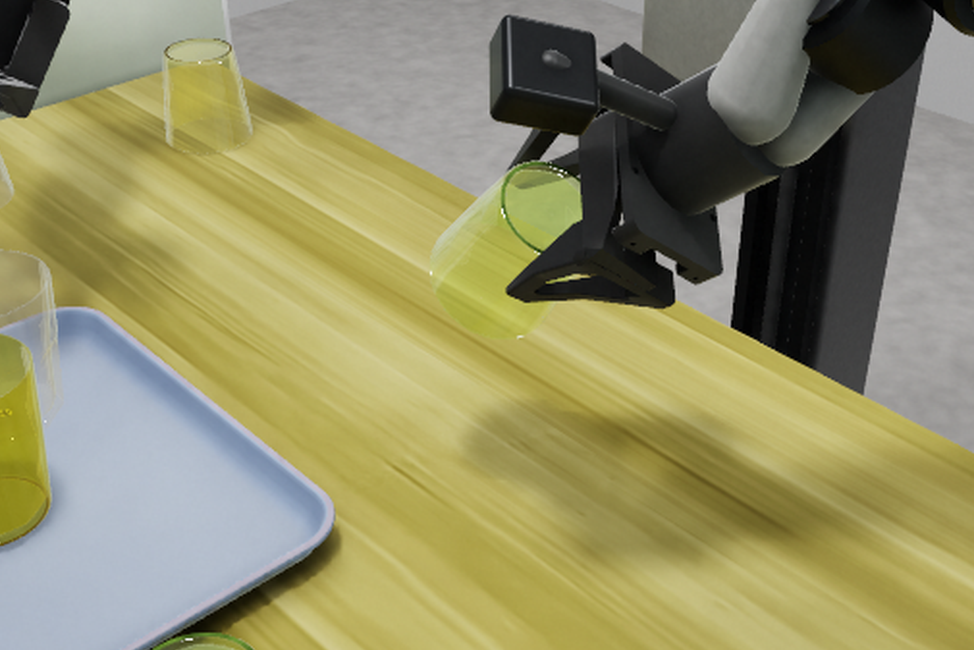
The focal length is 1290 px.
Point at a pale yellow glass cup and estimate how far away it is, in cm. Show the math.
Location: (213, 97)
Opposite edges: (208, 39), (208, 151)
Size in pixels = 151 - 39 = 112 px
Real size ≈ 9.6 cm
Depth = focal length × real size / size in pixels = 1290 × 9.6 / 112 = 110.6 cm
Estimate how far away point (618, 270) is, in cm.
57.5
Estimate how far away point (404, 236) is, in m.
0.966
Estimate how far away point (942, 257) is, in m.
2.433
